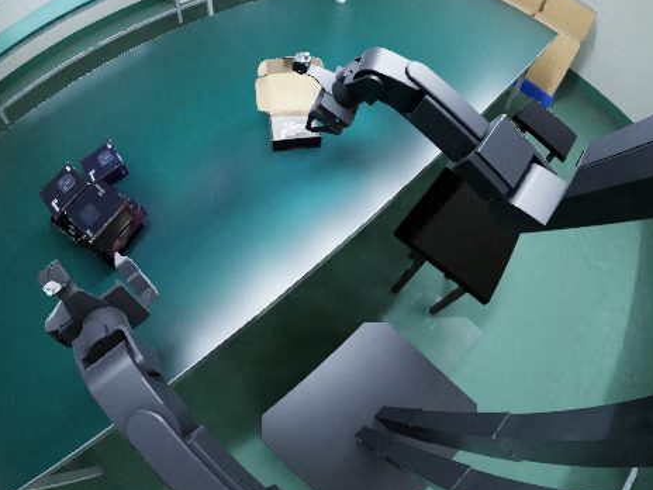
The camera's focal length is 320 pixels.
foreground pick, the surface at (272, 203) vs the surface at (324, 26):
the surface at (272, 203)
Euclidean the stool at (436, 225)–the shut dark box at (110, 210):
90.2 centimetres
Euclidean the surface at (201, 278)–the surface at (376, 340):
74.7 centimetres
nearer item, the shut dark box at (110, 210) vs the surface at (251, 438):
the shut dark box at (110, 210)
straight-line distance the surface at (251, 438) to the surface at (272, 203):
101.1 centimetres
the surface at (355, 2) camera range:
112.0 centimetres
